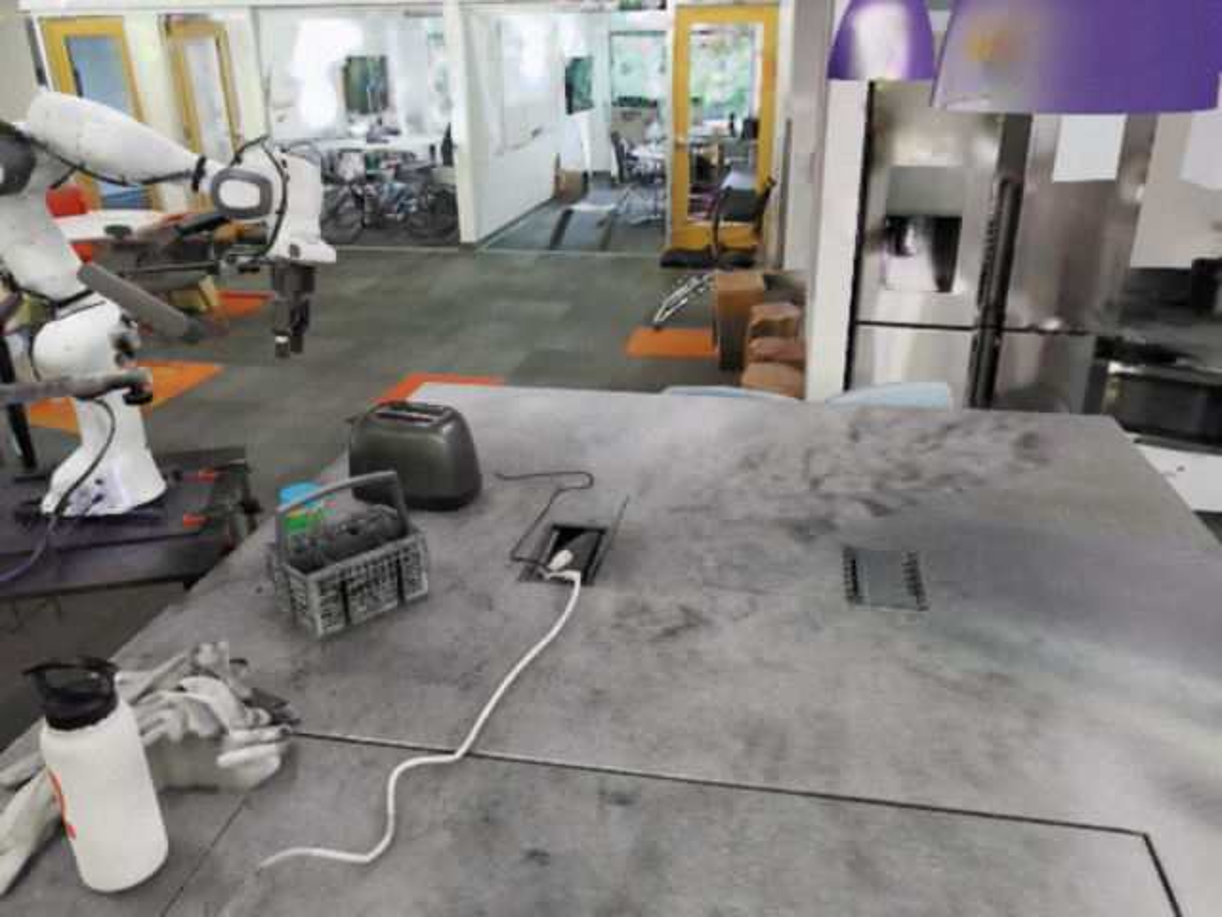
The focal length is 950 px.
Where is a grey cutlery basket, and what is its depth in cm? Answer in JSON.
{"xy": [331, 572], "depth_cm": 148.6}
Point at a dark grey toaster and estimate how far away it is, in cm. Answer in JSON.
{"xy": [445, 467], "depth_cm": 189.3}
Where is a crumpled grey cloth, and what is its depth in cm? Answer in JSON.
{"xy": [220, 730], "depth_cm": 119.2}
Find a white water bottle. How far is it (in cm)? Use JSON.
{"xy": [96, 786], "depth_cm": 100.7}
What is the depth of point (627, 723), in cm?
131.7
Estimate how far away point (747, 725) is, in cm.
130.9
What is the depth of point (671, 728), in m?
1.305
